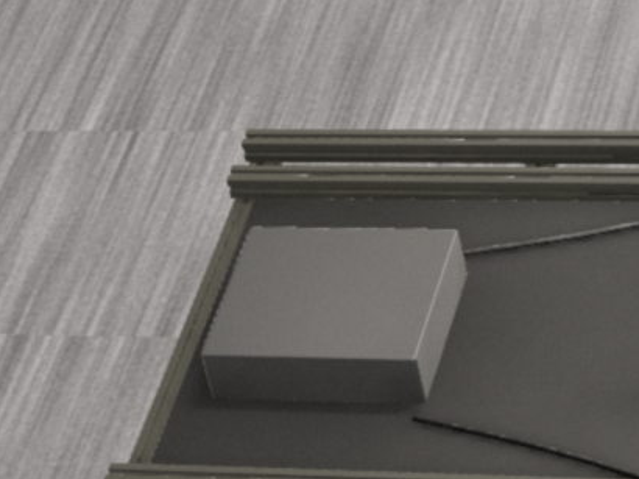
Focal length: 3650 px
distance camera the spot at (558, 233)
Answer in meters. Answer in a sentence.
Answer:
I'd estimate 4.37m.
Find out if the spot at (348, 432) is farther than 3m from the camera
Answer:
yes
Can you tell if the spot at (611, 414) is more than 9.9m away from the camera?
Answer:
no
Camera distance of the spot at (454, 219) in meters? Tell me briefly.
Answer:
Roughly 4.43m.
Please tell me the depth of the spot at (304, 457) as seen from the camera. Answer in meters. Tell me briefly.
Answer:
Approximately 4.15m.
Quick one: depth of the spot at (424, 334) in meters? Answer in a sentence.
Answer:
The camera is 4.17m from the spot at (424, 334).
